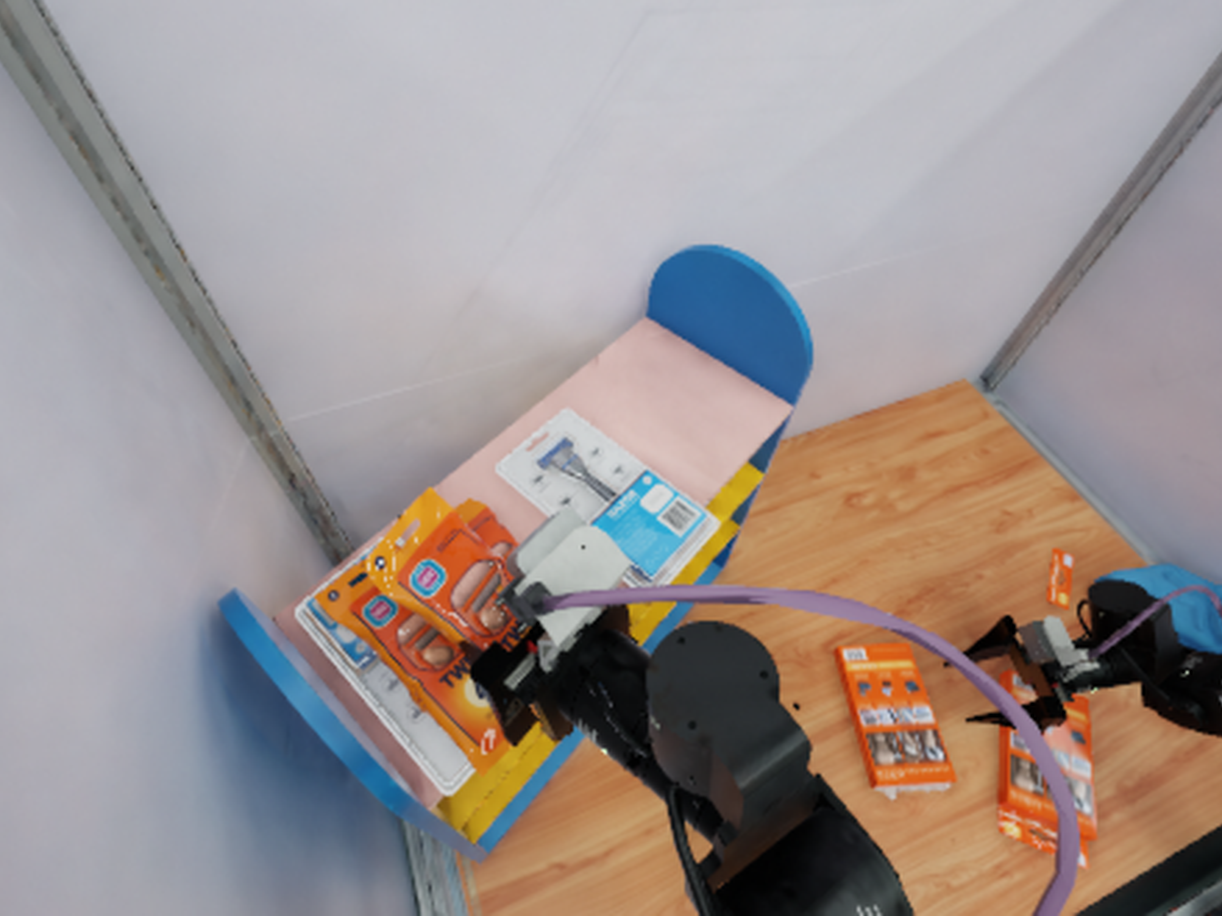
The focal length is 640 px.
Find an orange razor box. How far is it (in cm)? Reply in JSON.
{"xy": [881, 711], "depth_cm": 85.1}
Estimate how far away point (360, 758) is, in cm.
37.3
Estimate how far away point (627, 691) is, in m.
0.339
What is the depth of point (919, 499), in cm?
107.9
